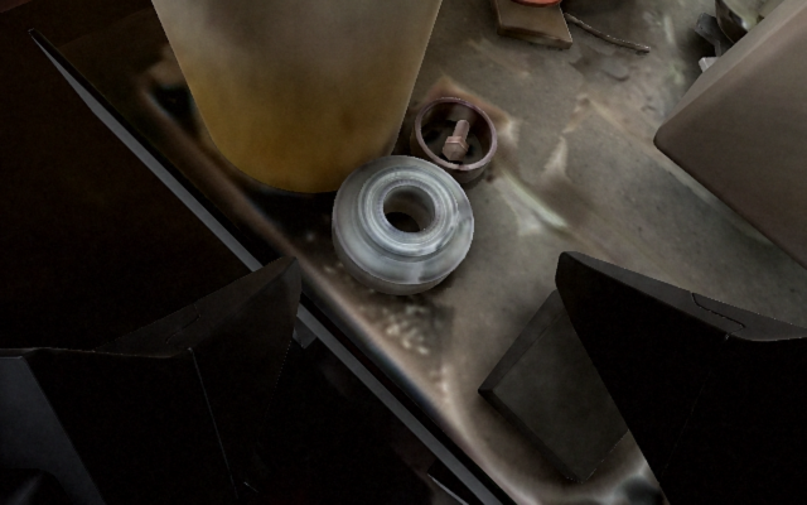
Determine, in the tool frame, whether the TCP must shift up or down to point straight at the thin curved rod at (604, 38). up
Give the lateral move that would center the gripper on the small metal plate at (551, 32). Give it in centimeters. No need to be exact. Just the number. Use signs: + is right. 7
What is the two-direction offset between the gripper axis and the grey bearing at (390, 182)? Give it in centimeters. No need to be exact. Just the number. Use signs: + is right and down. (-1, -2)
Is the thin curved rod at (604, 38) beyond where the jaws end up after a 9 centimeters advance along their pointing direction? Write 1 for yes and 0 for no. 1
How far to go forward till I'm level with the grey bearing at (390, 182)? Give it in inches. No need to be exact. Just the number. 1
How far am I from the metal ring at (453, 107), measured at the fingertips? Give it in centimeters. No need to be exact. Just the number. 9
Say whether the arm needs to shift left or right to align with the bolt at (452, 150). right
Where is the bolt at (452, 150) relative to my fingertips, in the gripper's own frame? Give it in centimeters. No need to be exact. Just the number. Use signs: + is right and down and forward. (1, -2, 6)
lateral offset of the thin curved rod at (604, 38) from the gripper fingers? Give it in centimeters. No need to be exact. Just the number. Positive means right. 11
